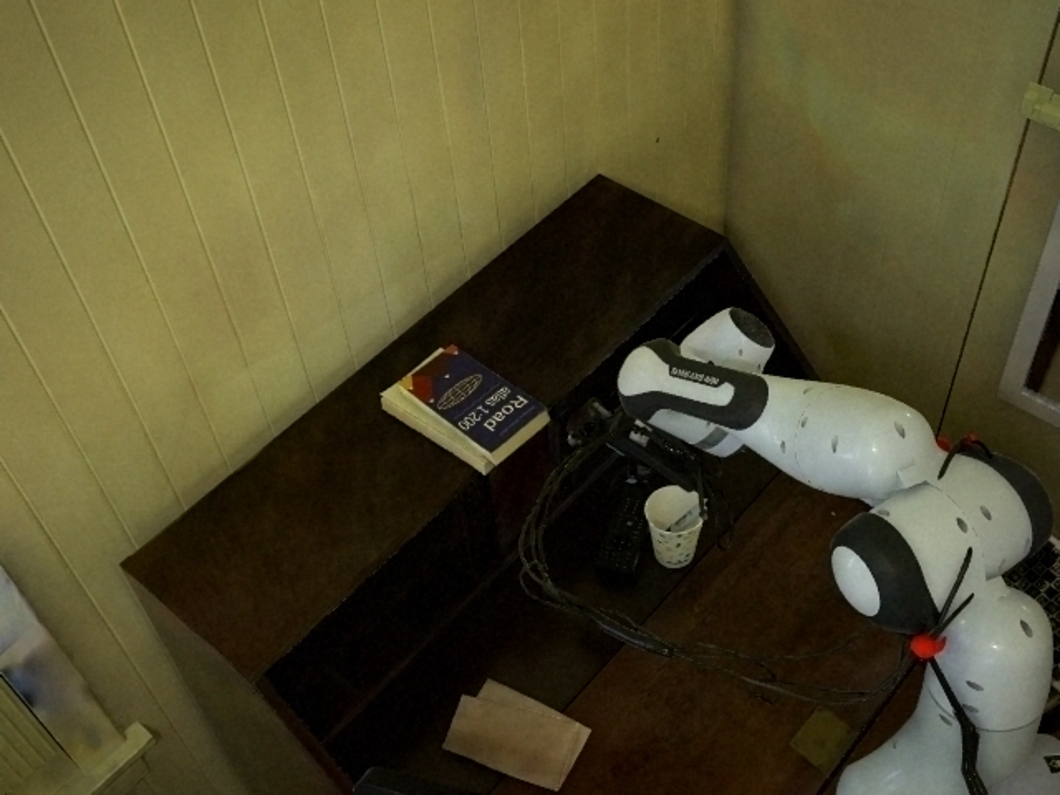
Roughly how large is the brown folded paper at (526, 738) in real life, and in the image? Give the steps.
Actual size ≈ 18.1 cm
Opposite edges: (457, 709), (576, 759)
Size in the image = sqrt((576 - 457)^2 + (759 - 709)^2) = 129 px
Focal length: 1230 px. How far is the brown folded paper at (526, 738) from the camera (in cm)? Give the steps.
Depth = focal length * actual size / size in the image = 1230 * 18.1 / 129 = 172.6 cm
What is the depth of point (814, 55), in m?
2.182
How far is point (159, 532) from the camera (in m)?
1.661
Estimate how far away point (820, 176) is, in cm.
235.0
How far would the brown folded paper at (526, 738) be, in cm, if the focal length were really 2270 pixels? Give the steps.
Depth = focal length * actual size / size in the image = 2270 * 18.1 / 129 = 318.5 cm
